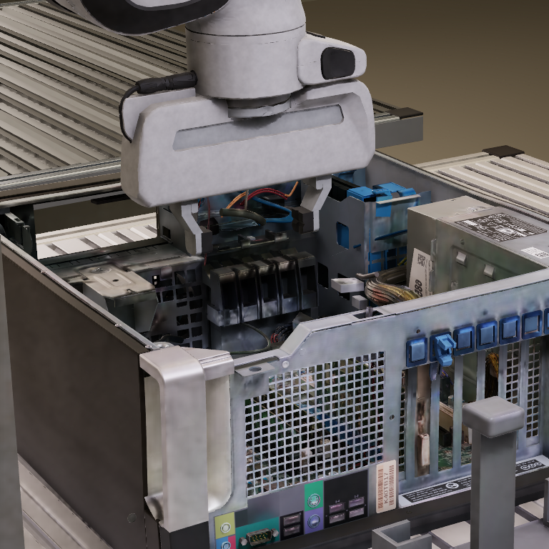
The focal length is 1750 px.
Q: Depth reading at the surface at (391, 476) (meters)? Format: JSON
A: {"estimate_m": 1.26}
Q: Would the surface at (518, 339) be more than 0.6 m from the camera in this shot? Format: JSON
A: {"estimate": true}
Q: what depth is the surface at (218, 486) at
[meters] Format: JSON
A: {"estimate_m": 1.20}
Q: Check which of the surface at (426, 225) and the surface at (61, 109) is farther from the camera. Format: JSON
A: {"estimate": "surface at (61, 109)"}
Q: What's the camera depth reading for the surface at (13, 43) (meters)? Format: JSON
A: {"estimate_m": 3.00}
